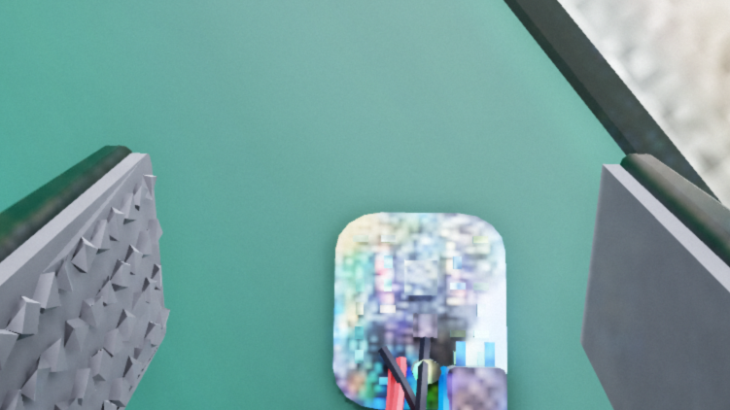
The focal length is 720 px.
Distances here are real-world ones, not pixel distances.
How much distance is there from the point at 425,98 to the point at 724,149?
6.6 cm

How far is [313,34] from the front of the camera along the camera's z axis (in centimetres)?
16.8

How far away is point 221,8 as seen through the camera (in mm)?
169

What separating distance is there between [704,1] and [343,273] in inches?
3.96

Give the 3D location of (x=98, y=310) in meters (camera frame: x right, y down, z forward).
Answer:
(-0.025, 0.010, 0.069)

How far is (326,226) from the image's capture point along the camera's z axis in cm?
16.1

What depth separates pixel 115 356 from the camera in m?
0.08

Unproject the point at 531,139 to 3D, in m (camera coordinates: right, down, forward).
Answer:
(0.038, -0.015, 0.164)

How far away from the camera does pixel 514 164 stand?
16.3 centimetres

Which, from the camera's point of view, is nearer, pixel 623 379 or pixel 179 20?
pixel 623 379

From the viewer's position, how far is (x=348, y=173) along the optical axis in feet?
0.54

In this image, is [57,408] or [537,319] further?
[537,319]

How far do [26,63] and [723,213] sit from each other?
154 millimetres

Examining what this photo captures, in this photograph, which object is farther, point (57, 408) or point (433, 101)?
point (433, 101)

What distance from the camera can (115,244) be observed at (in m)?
0.08

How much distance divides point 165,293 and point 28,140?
0.05 meters

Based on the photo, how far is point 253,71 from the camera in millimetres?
167
